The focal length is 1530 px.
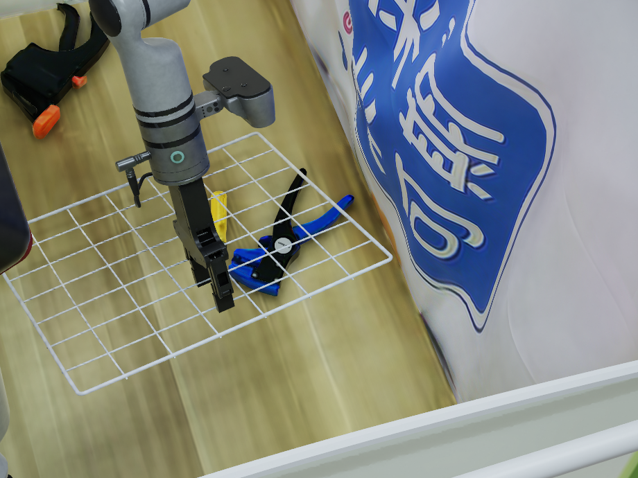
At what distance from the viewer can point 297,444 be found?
5.539ft

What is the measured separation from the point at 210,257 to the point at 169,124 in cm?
15.7

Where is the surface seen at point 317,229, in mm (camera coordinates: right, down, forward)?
(-1, -11, 1815)

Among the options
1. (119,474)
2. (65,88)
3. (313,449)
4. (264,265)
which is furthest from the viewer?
(65,88)

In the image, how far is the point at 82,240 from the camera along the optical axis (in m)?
1.801

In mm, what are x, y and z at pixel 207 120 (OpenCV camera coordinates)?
(-140, -147, 1904)

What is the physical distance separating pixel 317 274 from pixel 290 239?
52mm

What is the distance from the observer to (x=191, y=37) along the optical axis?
6.463 ft

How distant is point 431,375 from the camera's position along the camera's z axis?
5.726 ft

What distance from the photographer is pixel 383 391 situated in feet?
5.677

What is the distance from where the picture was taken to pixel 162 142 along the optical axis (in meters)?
1.435

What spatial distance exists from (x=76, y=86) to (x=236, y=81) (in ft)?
1.584

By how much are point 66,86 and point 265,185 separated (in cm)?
28.0

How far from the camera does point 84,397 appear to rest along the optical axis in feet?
5.569

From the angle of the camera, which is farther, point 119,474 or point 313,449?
point 119,474

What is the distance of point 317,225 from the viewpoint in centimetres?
181.8

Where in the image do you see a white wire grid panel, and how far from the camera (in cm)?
[113, 190], 176.9 cm

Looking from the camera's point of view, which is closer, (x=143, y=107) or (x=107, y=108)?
(x=143, y=107)
